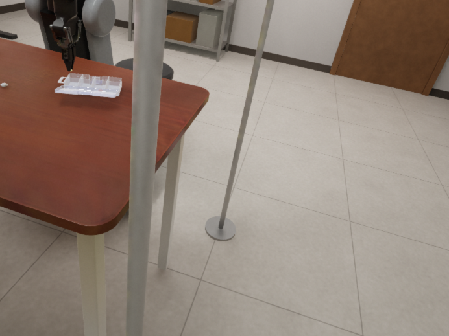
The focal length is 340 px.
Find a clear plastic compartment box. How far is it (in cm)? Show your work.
Position in the image: (75, 85)
Edges: (57, 82), (121, 87)
Size in pixels = √((121 - 57)² + (87 - 82)²) = 64 px
True size ≈ 15.7 cm
Depth = focal length × true size / size in pixels = 340 × 15.7 / 64 = 83.4 cm
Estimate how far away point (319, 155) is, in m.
2.216
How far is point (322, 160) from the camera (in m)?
2.159
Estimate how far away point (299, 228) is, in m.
1.611
